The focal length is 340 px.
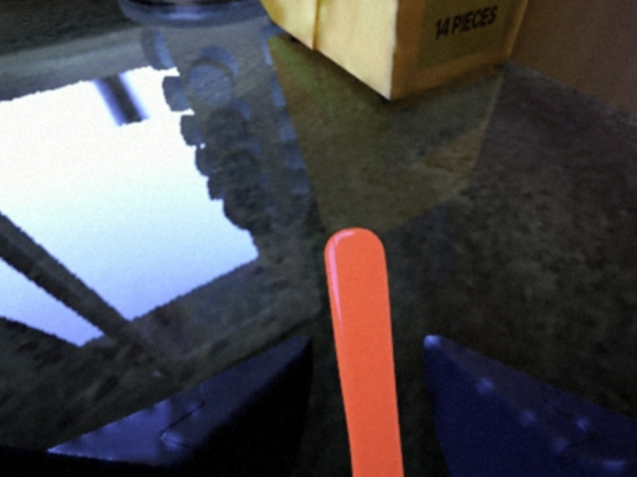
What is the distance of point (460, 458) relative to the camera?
0.057 meters

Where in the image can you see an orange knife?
(348,275)

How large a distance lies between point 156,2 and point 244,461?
0.401m

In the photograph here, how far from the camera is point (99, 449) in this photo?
38mm

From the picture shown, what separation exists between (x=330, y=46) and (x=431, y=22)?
0.076 m

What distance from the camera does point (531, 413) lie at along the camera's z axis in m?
0.039

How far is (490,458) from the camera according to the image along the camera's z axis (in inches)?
1.85

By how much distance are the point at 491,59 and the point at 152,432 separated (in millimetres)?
256

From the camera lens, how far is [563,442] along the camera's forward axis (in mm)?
33

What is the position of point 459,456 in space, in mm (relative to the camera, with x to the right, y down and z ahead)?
(26, 39, 58)

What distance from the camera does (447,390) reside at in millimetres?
63

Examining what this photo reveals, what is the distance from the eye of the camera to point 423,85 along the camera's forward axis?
0.196m

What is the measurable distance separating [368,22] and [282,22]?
11.6cm

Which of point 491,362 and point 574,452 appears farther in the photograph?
point 491,362

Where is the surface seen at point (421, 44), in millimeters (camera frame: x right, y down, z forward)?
(57, -104, 176)

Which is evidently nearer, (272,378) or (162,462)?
(162,462)

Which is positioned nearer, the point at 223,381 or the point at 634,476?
the point at 634,476

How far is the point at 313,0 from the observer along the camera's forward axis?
8.46 inches
